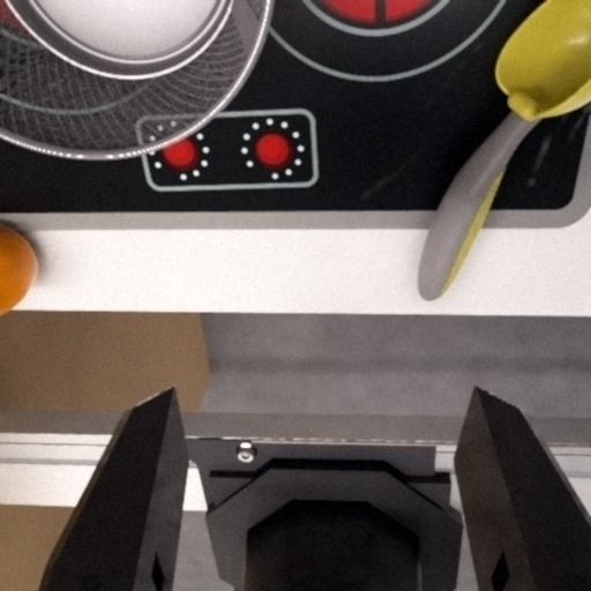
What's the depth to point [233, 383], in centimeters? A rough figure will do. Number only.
105
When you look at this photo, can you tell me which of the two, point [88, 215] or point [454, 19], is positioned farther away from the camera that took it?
point [88, 215]
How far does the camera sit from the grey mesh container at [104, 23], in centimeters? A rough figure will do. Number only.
24
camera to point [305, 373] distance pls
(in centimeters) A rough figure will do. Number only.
102
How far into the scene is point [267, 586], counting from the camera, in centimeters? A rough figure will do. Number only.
33
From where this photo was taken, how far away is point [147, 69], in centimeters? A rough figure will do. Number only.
24
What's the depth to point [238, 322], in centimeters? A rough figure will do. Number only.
98
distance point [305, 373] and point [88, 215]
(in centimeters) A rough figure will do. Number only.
76
